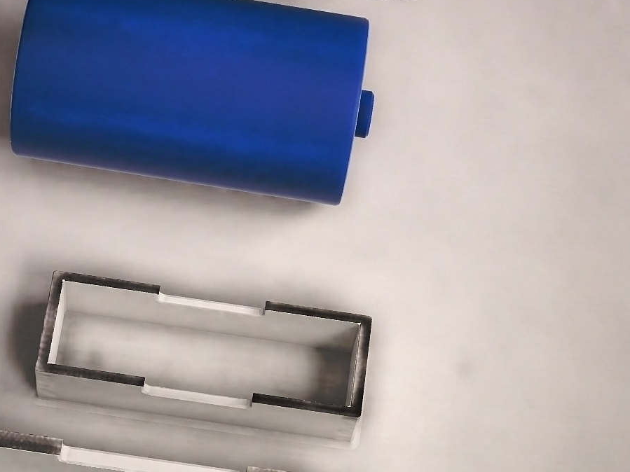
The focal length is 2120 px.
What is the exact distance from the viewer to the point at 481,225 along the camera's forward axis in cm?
38.1

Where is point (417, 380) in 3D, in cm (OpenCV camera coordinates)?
(1.8, 2.5, 36.7)

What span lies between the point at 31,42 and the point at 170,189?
42mm

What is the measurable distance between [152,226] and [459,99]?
62mm

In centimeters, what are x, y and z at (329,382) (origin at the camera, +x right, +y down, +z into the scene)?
(0.2, 2.5, 36.5)

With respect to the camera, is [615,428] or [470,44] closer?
[615,428]

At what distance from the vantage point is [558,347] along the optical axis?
372 millimetres

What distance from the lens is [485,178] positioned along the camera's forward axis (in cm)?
38.5

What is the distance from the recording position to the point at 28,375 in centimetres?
36.1

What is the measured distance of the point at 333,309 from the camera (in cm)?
37.1

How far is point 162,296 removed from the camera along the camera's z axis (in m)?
0.358

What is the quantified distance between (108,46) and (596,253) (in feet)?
0.315

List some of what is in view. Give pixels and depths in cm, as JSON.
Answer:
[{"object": "large blue cylinder", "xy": [144, 79], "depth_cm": 35.2}]

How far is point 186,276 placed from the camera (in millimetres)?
371

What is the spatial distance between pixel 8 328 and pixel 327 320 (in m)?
0.056

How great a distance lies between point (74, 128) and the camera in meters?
0.355

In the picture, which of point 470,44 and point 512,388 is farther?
point 470,44
